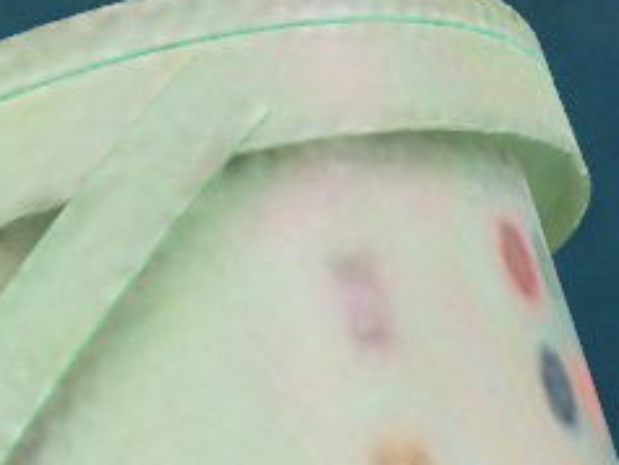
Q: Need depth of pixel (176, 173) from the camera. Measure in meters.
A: 0.251
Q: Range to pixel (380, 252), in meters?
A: 0.267
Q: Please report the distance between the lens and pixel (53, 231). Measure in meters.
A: 0.249
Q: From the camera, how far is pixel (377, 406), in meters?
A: 0.257
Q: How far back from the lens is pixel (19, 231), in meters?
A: 0.263
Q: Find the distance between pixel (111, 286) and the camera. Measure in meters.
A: 0.247
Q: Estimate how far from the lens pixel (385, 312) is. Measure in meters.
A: 0.264
